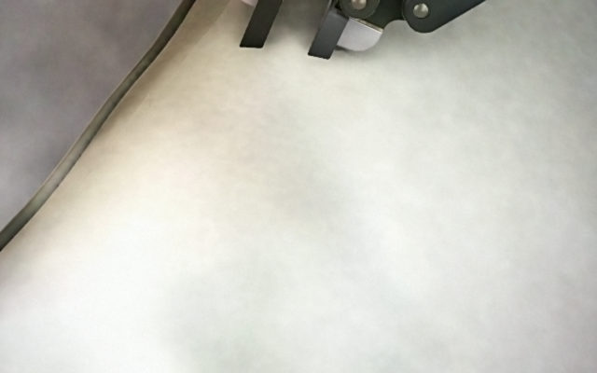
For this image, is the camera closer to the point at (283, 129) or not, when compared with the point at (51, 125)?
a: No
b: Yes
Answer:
b: Yes
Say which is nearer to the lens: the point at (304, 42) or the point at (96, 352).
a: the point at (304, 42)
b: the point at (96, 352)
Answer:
b: the point at (96, 352)
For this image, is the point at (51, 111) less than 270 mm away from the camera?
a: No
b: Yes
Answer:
a: No
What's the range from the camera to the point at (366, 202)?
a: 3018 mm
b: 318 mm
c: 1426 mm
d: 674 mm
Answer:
b: 318 mm
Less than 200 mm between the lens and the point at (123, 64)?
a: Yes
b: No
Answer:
b: No
